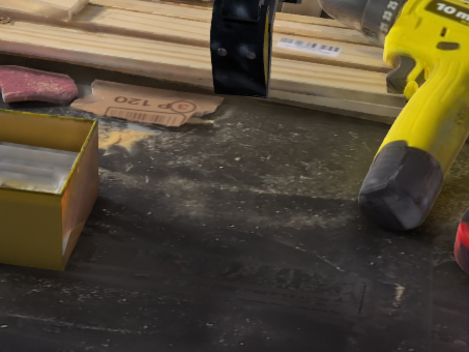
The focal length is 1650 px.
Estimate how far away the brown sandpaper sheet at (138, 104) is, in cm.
113.2
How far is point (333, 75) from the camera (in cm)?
109.2
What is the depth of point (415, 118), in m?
0.996
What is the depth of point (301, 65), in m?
1.102
